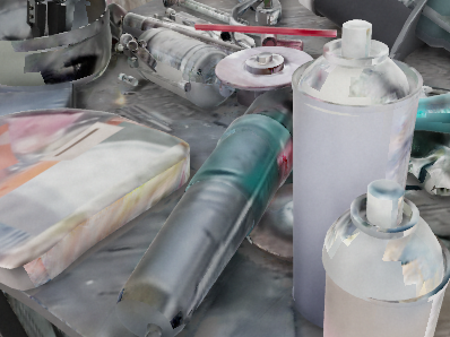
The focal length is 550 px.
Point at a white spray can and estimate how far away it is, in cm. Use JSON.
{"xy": [384, 248], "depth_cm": 21.9}
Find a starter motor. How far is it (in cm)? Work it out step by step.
Location: (167, 62)
Edge pixels: (123, 34), (237, 91)
Apparent size = sqrt((237 - 123)^2 + (91 - 34)^2) = 127 px
Physical size: about 14.2 cm
Depth = focal length * physical size / apparent size = 550 * 14.2 / 127 = 61.5 cm
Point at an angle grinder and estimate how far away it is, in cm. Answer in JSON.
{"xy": [176, 256], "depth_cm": 35.3}
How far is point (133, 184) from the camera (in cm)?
46.2
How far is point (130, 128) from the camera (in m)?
0.54
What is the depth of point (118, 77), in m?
0.71
